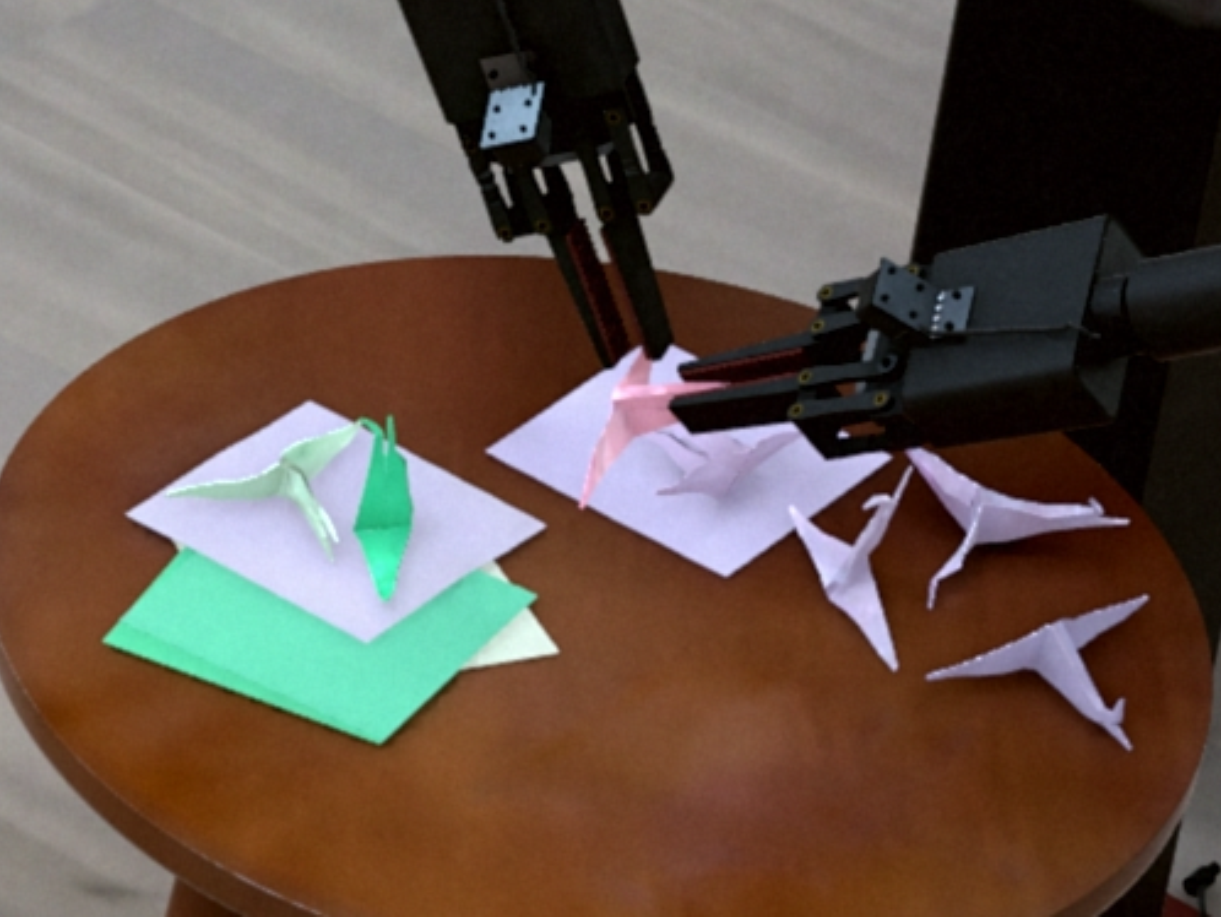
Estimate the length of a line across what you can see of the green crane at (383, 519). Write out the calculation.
Physical span: about 8.7 cm
Endpoints: (380, 597), (388, 414)
Span in the image = sqrt((388 - 380)^2 + (597 - 414)^2) = 183 px
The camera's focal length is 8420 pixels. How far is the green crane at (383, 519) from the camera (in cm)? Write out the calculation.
Distance = focal length * physical span / span in the image = 8420 * 8.7 / 183 = 400.3 cm
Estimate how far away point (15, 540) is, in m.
4.017
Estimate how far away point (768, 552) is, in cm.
408.6
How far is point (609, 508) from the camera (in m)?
4.097
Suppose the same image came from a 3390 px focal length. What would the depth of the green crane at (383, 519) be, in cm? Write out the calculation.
Distance = focal length * physical span / span in the image = 3390 * 8.7 / 183 = 161.2 cm
